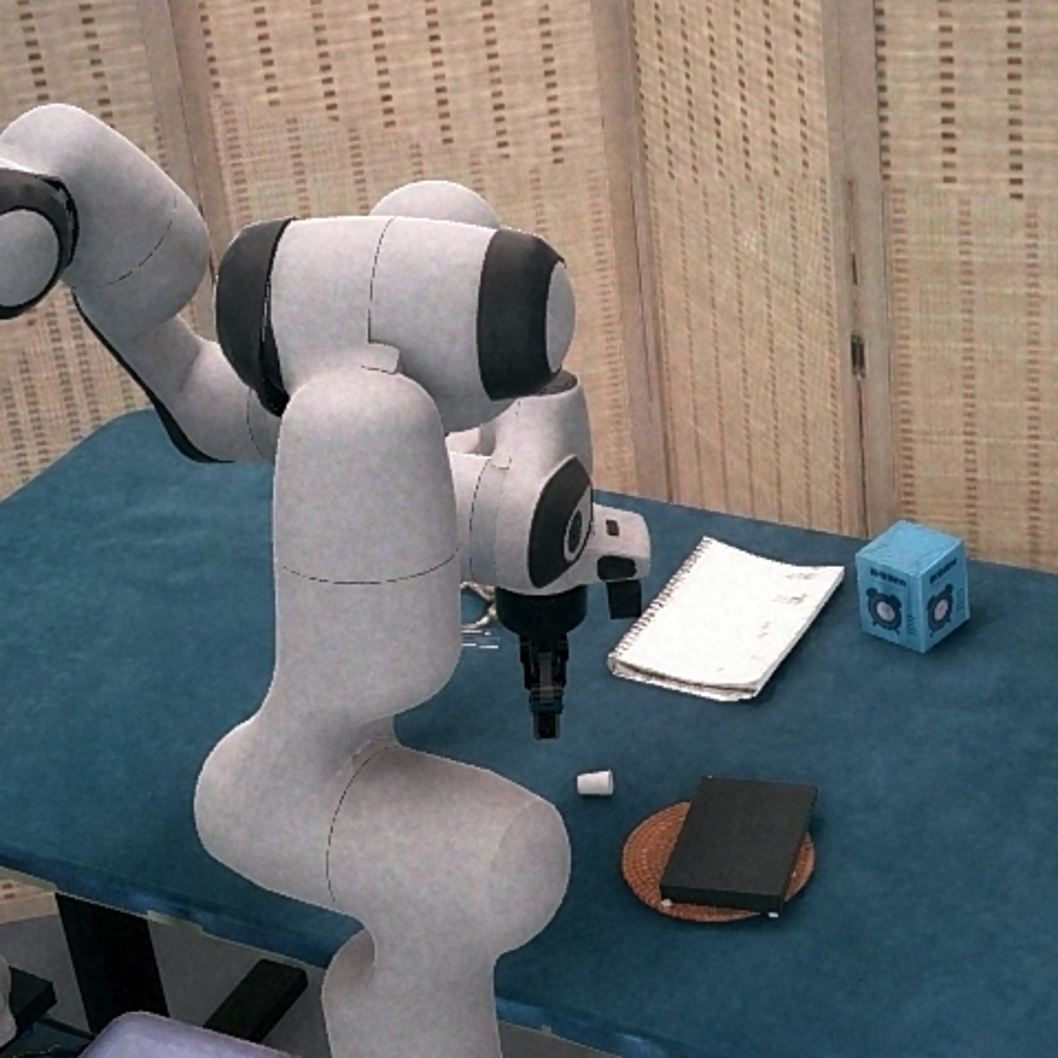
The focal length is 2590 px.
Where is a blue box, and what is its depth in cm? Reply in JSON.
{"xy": [924, 598], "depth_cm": 231.3}
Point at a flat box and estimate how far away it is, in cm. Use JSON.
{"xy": [704, 867], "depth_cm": 206.5}
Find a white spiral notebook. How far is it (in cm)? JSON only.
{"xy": [770, 609], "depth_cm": 240.7}
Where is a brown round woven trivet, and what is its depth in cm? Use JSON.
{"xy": [649, 858], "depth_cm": 211.2}
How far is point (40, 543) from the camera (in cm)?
266.1
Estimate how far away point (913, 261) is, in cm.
252.1
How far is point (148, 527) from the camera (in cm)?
266.7
